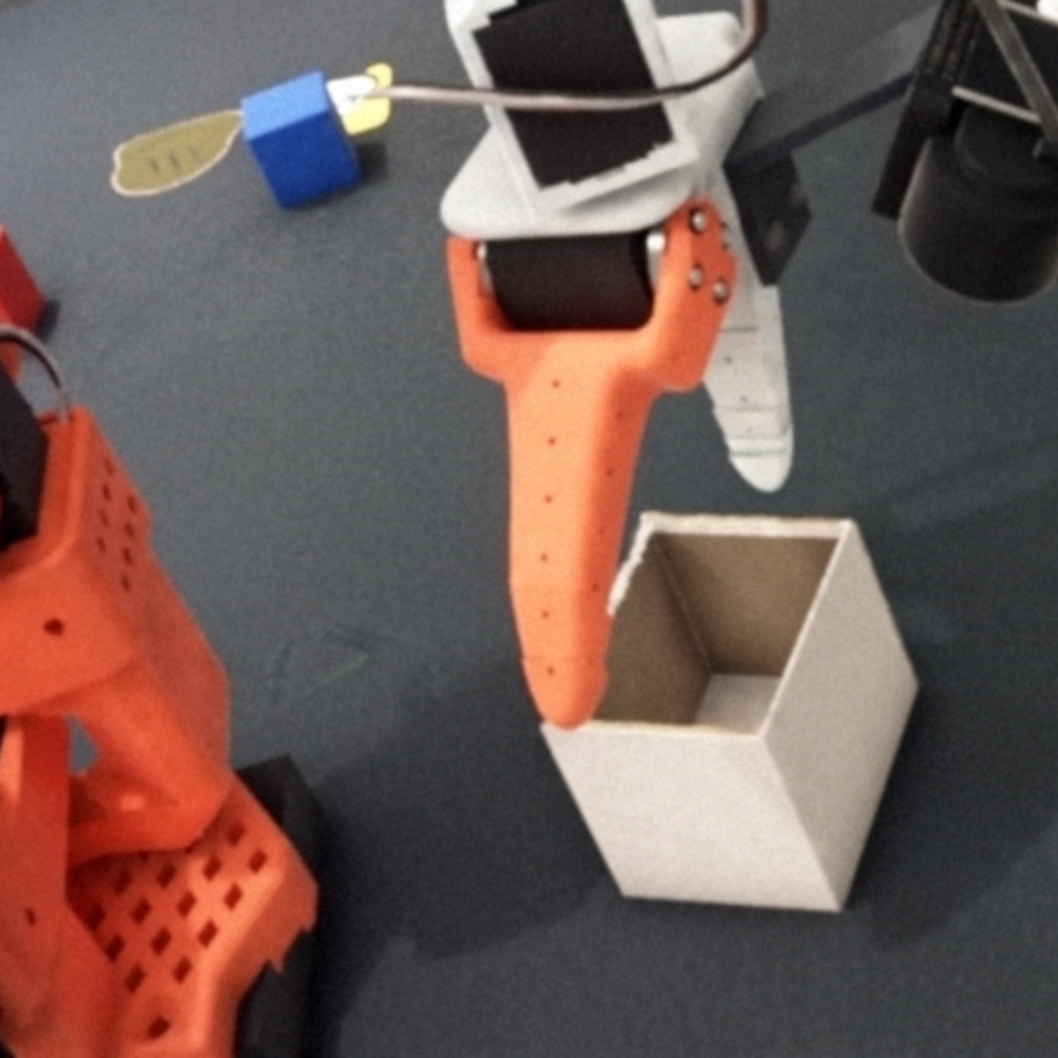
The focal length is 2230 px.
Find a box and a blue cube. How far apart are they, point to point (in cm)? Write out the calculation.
Box: at (765, 808), depth ≈ 42.6 cm
Blue cube: at (278, 137), depth ≈ 72.3 cm
Offset across the image ≈ 22.6 cm
Depth offset = 72.3 - 42.6 = 29.7 cm
Distance = √(offset across the image² + depth offset²) = √(22.6² + 29.7²) = 37.3 cm
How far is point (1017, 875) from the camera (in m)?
0.435
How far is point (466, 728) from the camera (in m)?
0.511
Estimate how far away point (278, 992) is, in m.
0.443
